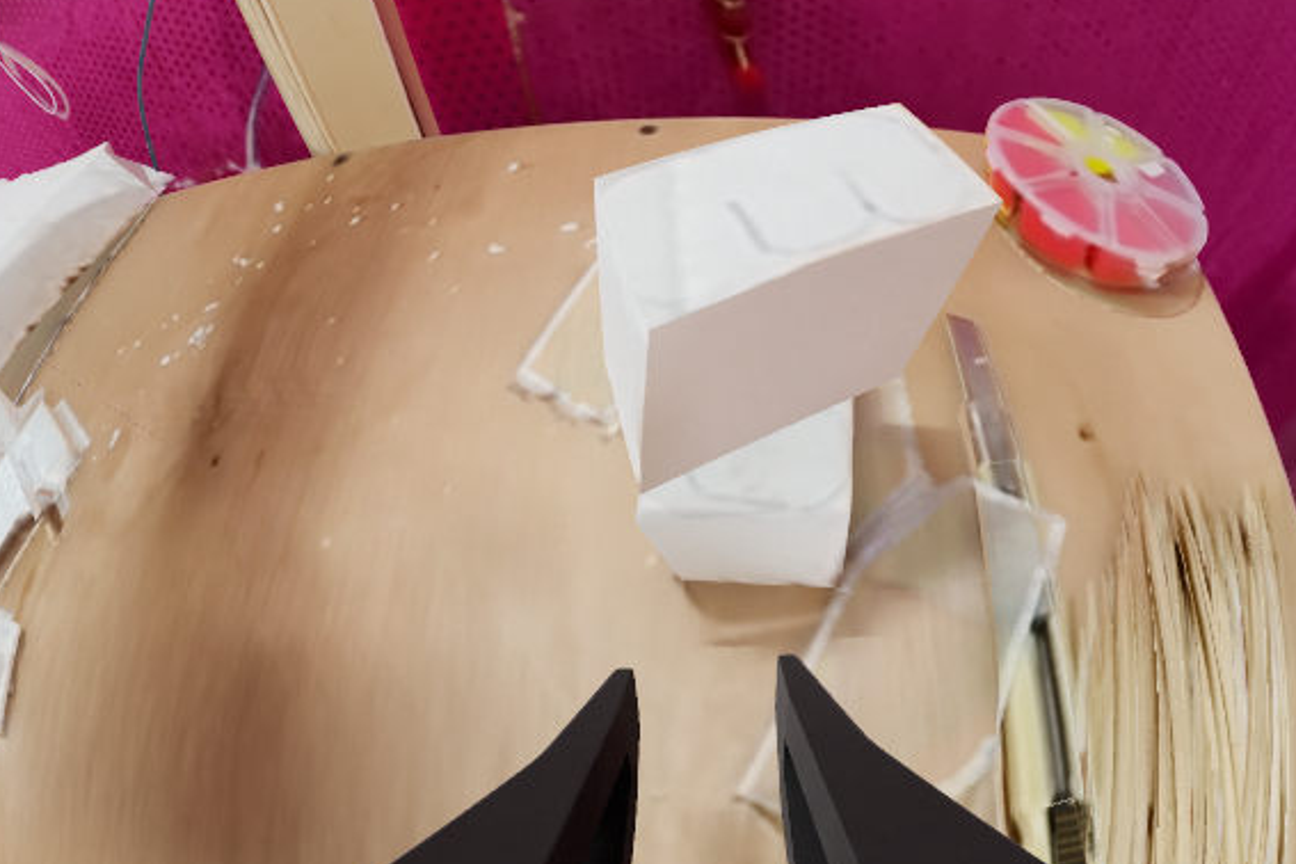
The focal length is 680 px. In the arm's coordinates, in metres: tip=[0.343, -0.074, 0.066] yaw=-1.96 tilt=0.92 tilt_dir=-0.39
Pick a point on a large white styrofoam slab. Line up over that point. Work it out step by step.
Large white styrofoam slab: at (12, 238)
Going straight down, the gripper lands at: (710, 725)
Gap right in the picture ≈ -0.357 m
Gap up in the picture ≈ 0.188 m
Picture right, in the arm's axes = (cos(yaw), sin(yaw)) = (cos(-1.96), sin(-1.96)) = (-0.379, -0.925)
Picture up, in the arm's axes = (-sin(yaw), cos(yaw)) = (0.925, -0.379)
Move = gap right × picture right + gap up × picture up = -0.357 × (-0.379, -0.925) + 0.188 × (0.925, -0.379) = (0.309, 0.259) m
New position = tip + move = (0.343, -0.074) + (0.309, 0.259) = (0.652, 0.185) m
Length of the move = √(0.309² + 0.259²) = 0.403 m
Lined up before moving (within 0.02 m)? 0.403 ≥ 0.02, so no
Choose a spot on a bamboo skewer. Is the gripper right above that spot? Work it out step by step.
Bamboo skewer: at (1096, 744)
Going straight down, the gripper lands at: (710, 725)
Gap right in the picture ≈ 0.108 m
Gap up in the picture ≈ -0.016 m
Picture right, in the arm's axes = (cos(yaw), sin(yaw)) = (cos(-1.96), sin(-1.96)) = (-0.379, -0.925)
Picture up, in the arm's axes = (-sin(yaw), cos(yaw)) = (0.925, -0.379)
Move = gap right × picture right + gap up × picture up = 0.108 × (-0.379, -0.925) + (-0.016) × (0.925, -0.379) = (-0.056, -0.094) m
New position = tip + move = (0.343, -0.074) + (-0.056, -0.094) = (0.287, -0.168) m
Length of the move = √((-0.056)² + (-0.094)²) = 0.109 m
Lined up (within 0.02 m)? 0.109 ≥ 0.02, so no
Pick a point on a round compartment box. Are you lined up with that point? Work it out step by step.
Round compartment box: at (1134, 218)
Going straight down, the gripper lands at: (710, 725)
Gap right in the picture ≈ 0.175 m
Gap up in the picture ≈ 0.169 m
Picture right, in the arm's axes = (cos(yaw), sin(yaw)) = (cos(-1.96), sin(-1.96)) = (-0.379, -0.925)
Picture up, in the arm's axes = (-sin(yaw), cos(yaw)) = (0.925, -0.379)
Move = gap right × picture right + gap up × picture up = 0.175 × (-0.379, -0.925) + 0.169 × (0.925, -0.379) = (0.090, -0.226) m
New position = tip + move = (0.343, -0.074) + (0.090, -0.226) = (0.433, -0.300) m
Length of the move = √(0.090² + (-0.226)²) = 0.243 m
Lined up (within 0.02 m)? 0.243 ≥ 0.02, so no
